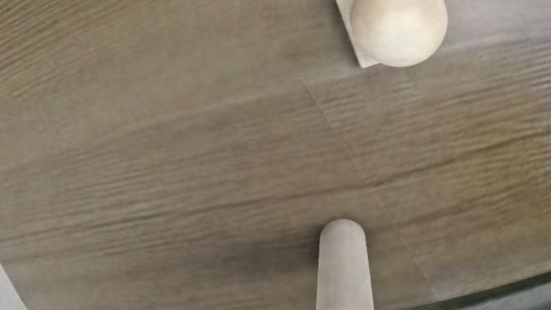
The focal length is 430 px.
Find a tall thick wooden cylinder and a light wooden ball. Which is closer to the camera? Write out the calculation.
Tall thick wooden cylinder: at (352, 285), depth ~ 20.4 cm
Light wooden ball: at (380, 26), depth ~ 15.7 cm
Depths: 15.7 < 20.4
Answer: light wooden ball
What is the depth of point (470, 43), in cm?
23.0
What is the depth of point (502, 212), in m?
0.268
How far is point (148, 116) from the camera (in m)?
0.243
